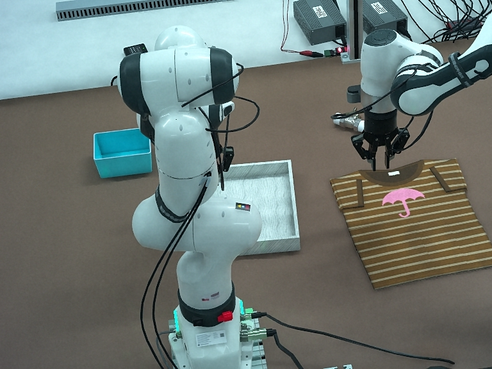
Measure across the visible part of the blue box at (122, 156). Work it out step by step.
Physical size ≈ 12.5 cm
Edges: (119, 130), (125, 175)
Size in the image = √((125 - 119)² + (175 - 130)²) = 45 px
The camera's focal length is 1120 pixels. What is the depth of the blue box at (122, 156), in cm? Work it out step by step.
Depth = focal length × physical size / size in the image = 1120 × 12.5 / 45 = 311.1 cm
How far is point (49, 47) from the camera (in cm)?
337.1
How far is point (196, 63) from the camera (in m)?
2.02
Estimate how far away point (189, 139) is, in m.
2.01
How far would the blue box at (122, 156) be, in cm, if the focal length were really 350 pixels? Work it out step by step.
Depth = focal length × physical size / size in the image = 350 × 12.5 / 45 = 97.2 cm
